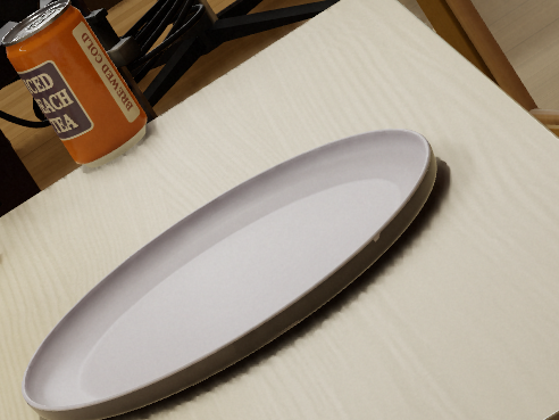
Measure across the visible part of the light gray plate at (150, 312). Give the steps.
Real size ~ 26.4 cm
Opposite edges: (32, 409), (429, 144)
Size in the image = sqrt((429 - 32)**2 + (409 - 144)**2) = 477 px
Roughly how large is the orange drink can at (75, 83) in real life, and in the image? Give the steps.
Real size ~ 11.6 cm
Opposite edges: (31, 14), (121, 154)
Size in the image = sqrt((121 - 31)**2 + (154 - 14)**2) = 166 px
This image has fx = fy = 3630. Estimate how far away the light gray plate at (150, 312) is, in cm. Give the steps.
Depth = focal length * real size / size in the image = 3630 * 26.4 / 477 = 200.9 cm
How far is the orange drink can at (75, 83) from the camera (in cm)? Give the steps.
Depth = focal length * real size / size in the image = 3630 * 11.6 / 166 = 253.7 cm
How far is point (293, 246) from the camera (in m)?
2.01
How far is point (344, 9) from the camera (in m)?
2.44
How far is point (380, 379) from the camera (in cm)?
175.8
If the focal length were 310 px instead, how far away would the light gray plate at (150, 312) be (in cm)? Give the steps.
Depth = focal length * real size / size in the image = 310 * 26.4 / 477 = 17.2 cm
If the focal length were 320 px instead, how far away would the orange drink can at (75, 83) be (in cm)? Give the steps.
Depth = focal length * real size / size in the image = 320 * 11.6 / 166 = 22.4 cm
